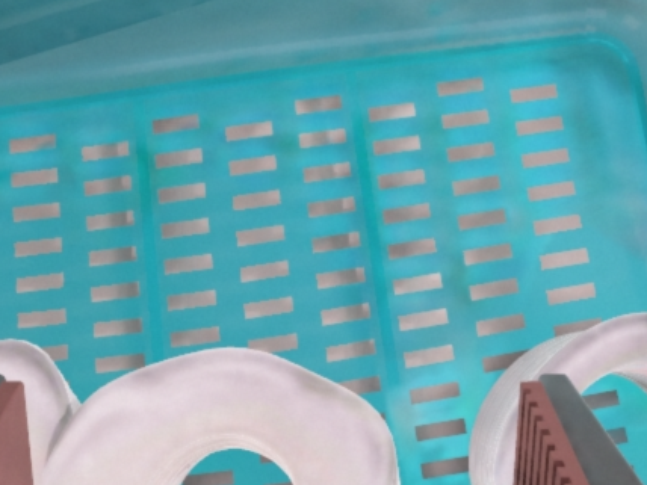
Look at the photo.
Judging by depth only, is pixel column 349, row 434 nearer to the viewer than pixel column 564, row 428?

no

Give me the range from the camera to pixel column 207, row 390. (Unit: inches) Just the number.

9.0

Report the depth value at pixel column 23, row 452. (Unit: inches) Just the number.

6.1

camera to pixel column 331, row 437 distance pls
(Unit: inches) Just the number.

9.1

Along the viewing direction, how far away is pixel column 165, row 399 (inches)? Just the number.

8.9

Looking at this photo, what's the depth of pixel column 109, row 434 (inches)? Just the number.

8.8

Pixel column 23, row 452 is how far from pixel column 331, row 437 (inches)? Just the number.

3.5

